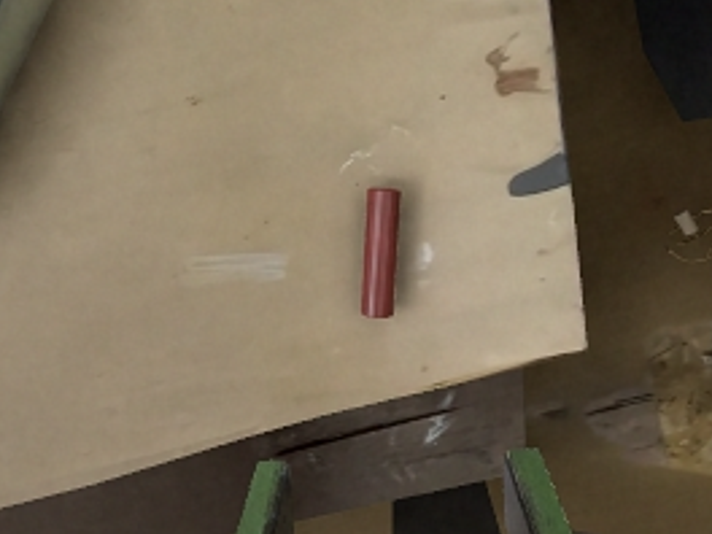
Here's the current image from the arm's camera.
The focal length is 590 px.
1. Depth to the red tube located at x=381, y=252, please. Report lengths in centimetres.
~29.7 cm.
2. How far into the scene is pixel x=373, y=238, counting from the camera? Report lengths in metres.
~0.297 m.
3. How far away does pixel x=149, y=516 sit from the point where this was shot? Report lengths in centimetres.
~65.9 cm.
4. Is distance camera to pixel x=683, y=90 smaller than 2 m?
Yep.
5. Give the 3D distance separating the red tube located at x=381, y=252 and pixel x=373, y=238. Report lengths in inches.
~0.3 in.
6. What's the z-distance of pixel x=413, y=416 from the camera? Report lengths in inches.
~24.4 in.
